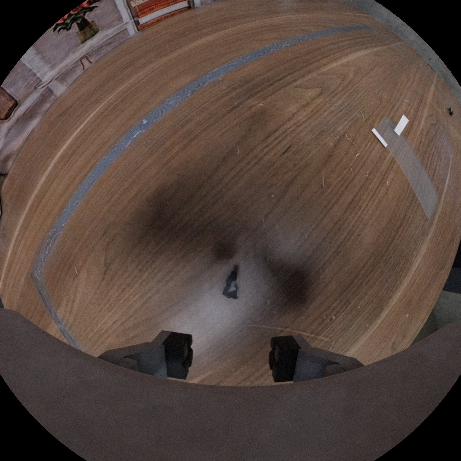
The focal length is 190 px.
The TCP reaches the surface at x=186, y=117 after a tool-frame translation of 0.048 m left, 0.188 m up and 0.071 m forward.
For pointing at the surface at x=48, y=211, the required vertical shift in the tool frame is up.
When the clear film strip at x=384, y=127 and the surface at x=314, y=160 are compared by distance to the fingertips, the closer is the surface at x=314, y=160.
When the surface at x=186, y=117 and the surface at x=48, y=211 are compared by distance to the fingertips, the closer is the surface at x=186, y=117.
